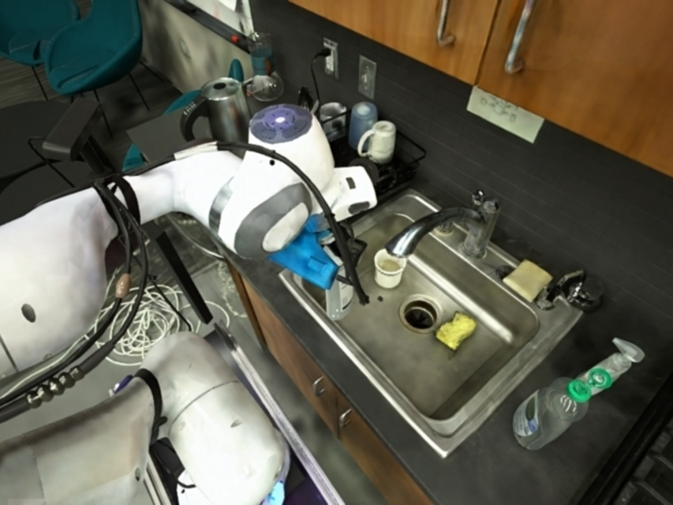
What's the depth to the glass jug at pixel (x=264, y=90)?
142 centimetres
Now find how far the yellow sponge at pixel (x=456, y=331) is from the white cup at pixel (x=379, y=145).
55 centimetres
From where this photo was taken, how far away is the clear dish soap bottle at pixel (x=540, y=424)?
64 centimetres
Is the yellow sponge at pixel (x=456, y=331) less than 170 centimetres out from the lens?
Yes
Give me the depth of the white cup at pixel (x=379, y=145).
111 centimetres
